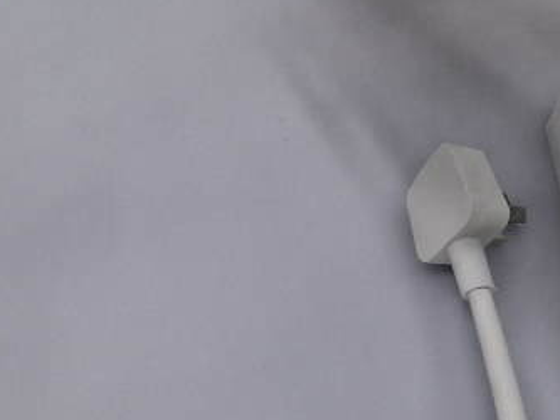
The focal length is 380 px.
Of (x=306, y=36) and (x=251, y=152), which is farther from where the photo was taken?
(x=306, y=36)

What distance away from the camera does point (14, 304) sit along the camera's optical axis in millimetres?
184

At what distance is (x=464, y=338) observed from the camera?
0.389ft

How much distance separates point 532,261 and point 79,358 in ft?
0.568

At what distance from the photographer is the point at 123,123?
238mm

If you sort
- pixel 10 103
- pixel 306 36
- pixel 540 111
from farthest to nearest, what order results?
pixel 10 103 → pixel 306 36 → pixel 540 111

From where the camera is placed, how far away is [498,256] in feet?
0.423

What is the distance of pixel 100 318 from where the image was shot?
168mm

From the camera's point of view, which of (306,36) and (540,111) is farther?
(306,36)

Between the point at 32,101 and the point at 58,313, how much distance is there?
16.0cm

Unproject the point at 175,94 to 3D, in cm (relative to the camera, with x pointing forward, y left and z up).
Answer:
(24.1, 5.7, 6.9)

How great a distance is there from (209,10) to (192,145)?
137 millimetres

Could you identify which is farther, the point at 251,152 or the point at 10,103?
the point at 10,103

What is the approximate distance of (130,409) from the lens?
0.144 meters

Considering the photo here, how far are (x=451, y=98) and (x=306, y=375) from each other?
0.485 feet

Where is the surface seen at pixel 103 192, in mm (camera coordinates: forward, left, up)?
(209, 82, 9)

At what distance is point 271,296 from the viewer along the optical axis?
150 millimetres

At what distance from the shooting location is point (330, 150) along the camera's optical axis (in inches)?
7.19

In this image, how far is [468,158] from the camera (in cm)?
11.9

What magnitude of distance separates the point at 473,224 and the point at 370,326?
52 mm

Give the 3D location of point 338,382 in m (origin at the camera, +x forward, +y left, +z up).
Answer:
(0.125, -0.022, -0.058)

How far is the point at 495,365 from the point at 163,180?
16.7 centimetres

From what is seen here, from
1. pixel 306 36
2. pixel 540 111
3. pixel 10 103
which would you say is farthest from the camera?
pixel 10 103
